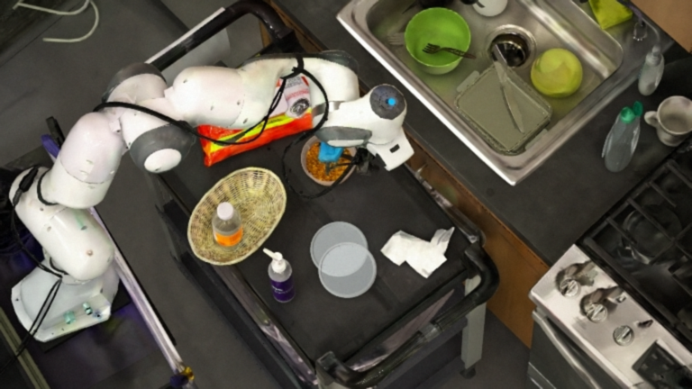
Question: What's the distance from my viewpoint to the beige woven basket at [275, 217]?
Answer: 13.2 ft.

Question: Need the farther of the spot at pixel [64, 169] and the spot at pixel [369, 361] from the camera.
Answer: The spot at pixel [369, 361].

Question: How far away from the viewer does the spot at pixel [91, 26] sit?
Answer: 17.0 ft.

Question: dist the clear dish soap bottle at [624, 141] to the beige woven basket at [275, 217]?
Answer: 2.4 ft.

